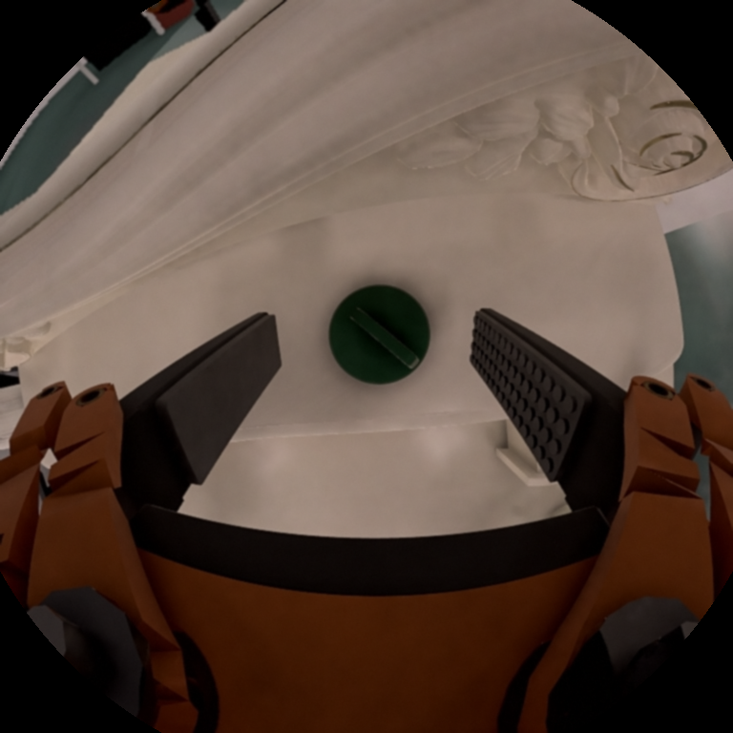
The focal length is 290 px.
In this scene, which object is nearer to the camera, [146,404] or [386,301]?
[146,404]

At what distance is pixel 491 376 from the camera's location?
3.27 inches

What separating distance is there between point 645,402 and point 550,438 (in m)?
0.025

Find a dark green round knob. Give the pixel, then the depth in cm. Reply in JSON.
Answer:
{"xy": [364, 343], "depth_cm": 14.7}

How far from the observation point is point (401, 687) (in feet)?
0.029

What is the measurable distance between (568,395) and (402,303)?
112mm

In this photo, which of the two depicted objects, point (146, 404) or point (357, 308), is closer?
point (146, 404)

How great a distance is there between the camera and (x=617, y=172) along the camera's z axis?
7.3 cm

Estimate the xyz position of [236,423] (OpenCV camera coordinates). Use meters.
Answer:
(-0.033, 0.014, 0.068)

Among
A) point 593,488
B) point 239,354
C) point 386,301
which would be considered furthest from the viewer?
point 386,301

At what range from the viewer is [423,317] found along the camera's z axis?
14.8 cm

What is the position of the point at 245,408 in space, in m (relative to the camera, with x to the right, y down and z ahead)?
(-0.033, 0.011, 0.074)

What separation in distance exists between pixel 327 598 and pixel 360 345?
0.444 ft

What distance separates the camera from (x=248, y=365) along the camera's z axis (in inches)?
3.01

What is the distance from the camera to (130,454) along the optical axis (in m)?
0.034

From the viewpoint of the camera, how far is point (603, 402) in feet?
0.117

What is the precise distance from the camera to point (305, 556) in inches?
0.73
